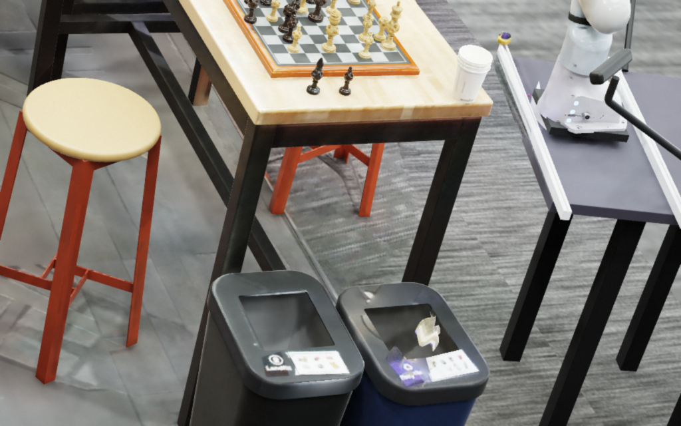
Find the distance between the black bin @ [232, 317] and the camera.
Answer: around 4.29 m
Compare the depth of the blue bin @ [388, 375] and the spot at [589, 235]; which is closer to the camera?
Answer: the blue bin @ [388, 375]
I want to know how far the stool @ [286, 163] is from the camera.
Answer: around 5.49 m
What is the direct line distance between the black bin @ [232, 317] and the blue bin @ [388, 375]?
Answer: around 0.37 m
